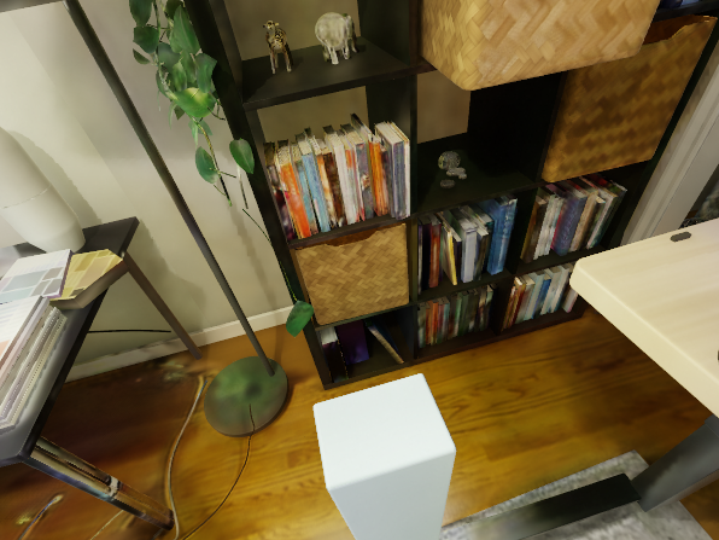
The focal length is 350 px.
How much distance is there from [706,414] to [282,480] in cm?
141.1

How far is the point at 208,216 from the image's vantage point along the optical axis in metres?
1.22

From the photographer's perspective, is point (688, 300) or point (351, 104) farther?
point (351, 104)

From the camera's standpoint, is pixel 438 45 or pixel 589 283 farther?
pixel 438 45

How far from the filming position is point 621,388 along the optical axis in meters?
1.29

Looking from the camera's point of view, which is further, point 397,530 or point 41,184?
point 41,184

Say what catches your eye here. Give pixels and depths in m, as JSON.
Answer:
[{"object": "book", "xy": [354, 138], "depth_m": 0.820}, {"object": "white elephant figurine", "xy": [332, 23], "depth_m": 0.731}, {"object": "green trailing plant", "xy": [182, 85], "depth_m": 0.686}]

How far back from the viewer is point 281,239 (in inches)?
34.49

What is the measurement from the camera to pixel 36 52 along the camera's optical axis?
818mm

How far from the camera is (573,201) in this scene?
1113 millimetres

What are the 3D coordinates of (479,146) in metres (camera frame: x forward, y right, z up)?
(1.155, 0.391, 0.404)

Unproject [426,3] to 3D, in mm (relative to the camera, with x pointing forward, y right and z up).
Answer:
(633, 121, 486)

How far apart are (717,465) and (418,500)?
0.80 m

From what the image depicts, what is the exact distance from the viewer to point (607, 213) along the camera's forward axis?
45.39 inches

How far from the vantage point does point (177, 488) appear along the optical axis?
119.5 centimetres

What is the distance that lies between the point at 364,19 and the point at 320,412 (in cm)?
96.0

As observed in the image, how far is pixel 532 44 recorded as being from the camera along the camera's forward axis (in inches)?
21.44

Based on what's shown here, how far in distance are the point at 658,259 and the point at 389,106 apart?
0.69 meters
